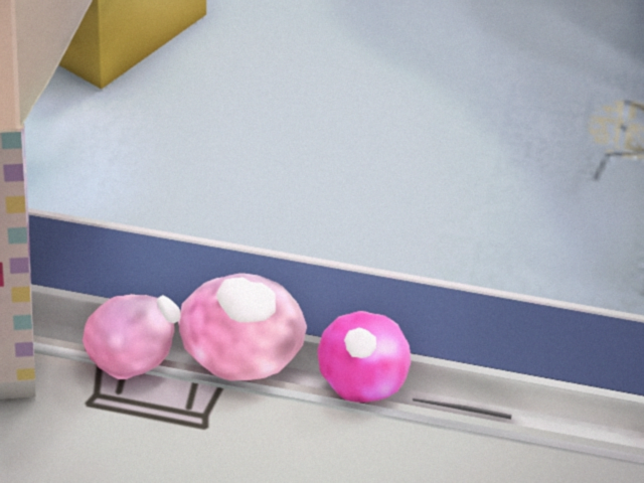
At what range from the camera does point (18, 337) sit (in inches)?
19.80

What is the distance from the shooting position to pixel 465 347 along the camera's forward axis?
0.541 meters

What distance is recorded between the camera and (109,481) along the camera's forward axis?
0.503 meters

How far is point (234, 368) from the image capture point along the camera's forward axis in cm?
52.0

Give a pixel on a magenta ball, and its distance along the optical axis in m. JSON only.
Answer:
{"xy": [368, 365], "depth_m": 0.515}

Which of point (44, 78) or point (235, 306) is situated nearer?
point (44, 78)

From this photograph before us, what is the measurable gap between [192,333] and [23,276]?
0.056 meters

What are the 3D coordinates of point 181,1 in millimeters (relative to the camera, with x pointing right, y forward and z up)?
(-78, 1041, 134)

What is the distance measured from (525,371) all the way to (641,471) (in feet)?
0.149

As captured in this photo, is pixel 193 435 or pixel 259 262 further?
pixel 259 262

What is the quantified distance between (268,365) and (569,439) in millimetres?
86

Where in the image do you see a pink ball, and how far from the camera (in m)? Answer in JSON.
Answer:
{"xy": [122, 345], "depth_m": 0.517}

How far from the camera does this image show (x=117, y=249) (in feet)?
1.847

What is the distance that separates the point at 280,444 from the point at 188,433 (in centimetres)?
2.5

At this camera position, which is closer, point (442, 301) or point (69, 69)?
point (442, 301)

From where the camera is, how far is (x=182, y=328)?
0.527 m

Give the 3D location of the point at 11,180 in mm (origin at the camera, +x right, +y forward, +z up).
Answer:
(-77, 464, 15)

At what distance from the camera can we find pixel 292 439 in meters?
0.515

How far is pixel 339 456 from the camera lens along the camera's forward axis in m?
0.511
